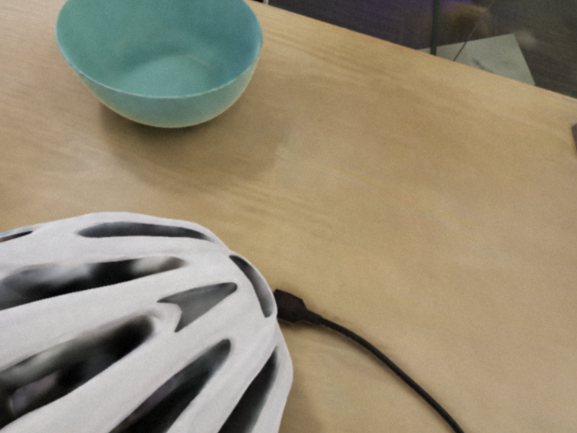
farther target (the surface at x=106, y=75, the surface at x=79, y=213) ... The surface at x=106, y=75.
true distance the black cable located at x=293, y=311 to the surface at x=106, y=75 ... 287 mm.
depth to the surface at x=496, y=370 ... 299 mm.
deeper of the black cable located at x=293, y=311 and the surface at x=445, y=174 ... The surface at x=445, y=174.
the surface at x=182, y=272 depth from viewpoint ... 181 mm.
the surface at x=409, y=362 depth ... 291 mm.
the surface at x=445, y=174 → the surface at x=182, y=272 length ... 307 mm.
